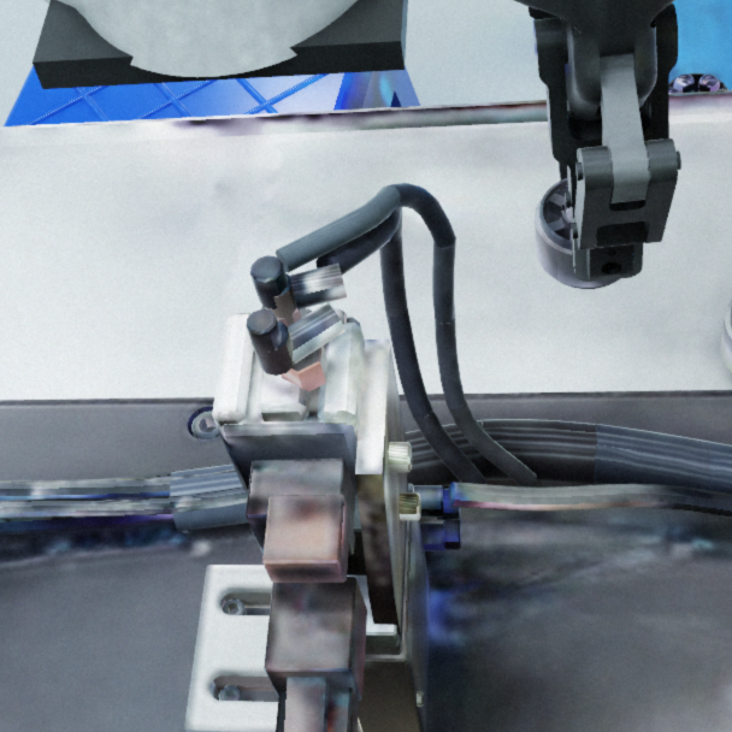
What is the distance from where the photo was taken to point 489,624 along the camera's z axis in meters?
0.454

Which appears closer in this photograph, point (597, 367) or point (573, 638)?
point (573, 638)

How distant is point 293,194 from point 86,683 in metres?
0.227

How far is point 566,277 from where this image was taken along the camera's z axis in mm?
491

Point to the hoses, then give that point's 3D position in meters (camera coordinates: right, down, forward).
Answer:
(365, 218), at (0.000, -0.035, 0.336)

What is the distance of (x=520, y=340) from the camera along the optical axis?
53.4 cm

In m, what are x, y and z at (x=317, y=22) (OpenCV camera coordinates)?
(-0.022, -0.153, 0.624)

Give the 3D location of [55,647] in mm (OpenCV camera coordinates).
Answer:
(-101, 92, 465)

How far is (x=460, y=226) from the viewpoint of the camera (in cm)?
57.0

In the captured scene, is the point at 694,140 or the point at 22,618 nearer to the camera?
the point at 22,618

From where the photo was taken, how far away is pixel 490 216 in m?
0.572

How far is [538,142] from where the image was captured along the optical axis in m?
0.592

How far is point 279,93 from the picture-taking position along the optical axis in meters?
1.146

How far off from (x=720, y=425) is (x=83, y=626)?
0.731 feet

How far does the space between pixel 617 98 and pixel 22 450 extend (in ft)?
0.835

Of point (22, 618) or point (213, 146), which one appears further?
point (213, 146)

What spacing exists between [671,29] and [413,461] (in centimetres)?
16.1

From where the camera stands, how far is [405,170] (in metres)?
0.592
